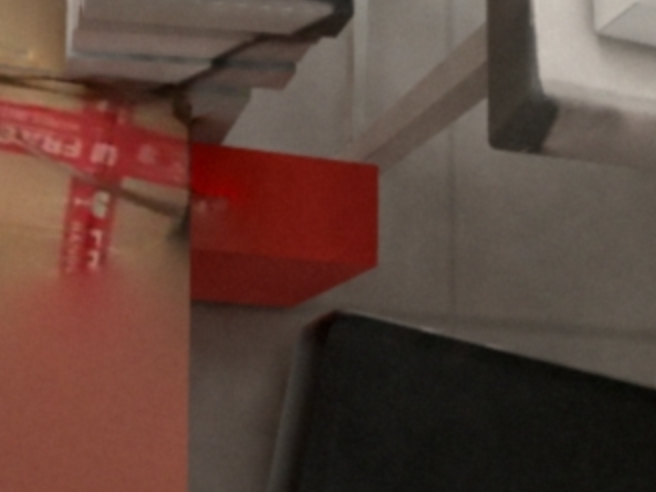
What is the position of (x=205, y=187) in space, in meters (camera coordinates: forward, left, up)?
(0.907, 0.126, 0.061)

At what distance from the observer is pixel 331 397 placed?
3.383ft

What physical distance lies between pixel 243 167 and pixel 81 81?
21.7 centimetres

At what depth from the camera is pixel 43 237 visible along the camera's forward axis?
722 mm

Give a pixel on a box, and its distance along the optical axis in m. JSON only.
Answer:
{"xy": [301, 3], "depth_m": 0.640}

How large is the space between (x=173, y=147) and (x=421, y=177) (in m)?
0.651

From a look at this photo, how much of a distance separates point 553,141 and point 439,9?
0.899 meters

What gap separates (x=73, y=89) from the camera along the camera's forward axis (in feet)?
2.472

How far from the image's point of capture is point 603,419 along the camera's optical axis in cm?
113.2

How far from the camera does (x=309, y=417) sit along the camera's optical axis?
1031 mm

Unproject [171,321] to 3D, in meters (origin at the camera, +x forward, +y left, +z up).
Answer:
(0.742, 0.131, -0.062)

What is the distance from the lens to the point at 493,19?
60.6 centimetres

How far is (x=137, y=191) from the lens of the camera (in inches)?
29.69

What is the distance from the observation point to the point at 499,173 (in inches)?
55.32
